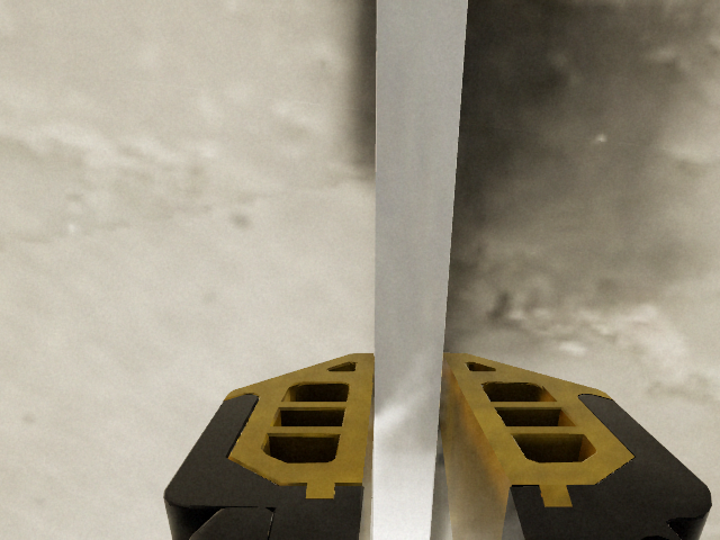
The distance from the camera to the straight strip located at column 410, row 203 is 13 cm.
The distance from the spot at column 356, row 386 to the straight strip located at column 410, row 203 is 3 cm.
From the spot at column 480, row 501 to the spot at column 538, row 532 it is 3 cm.
